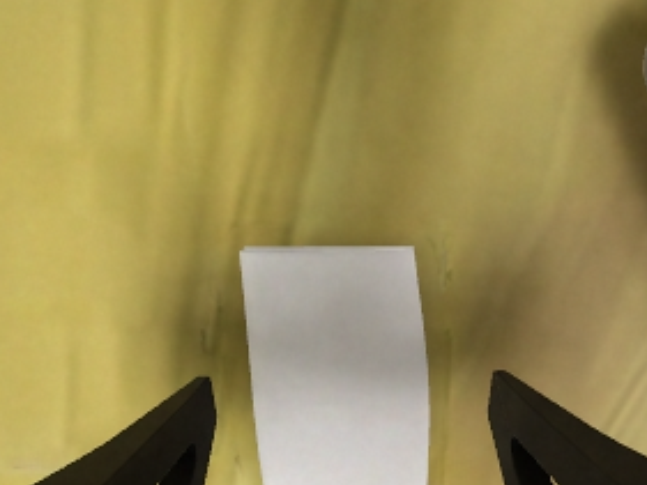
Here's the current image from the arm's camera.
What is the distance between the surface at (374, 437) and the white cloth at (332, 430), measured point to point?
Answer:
Approx. 14 millimeters.
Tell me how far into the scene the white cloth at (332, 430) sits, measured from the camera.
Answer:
Approx. 148 millimeters.
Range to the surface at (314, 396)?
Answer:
Approx. 142 millimeters.
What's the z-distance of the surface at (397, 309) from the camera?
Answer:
Approx. 127 millimeters.
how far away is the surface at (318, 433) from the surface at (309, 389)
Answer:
Approx. 19 millimeters.
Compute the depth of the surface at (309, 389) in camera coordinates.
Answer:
Approx. 141 millimeters.
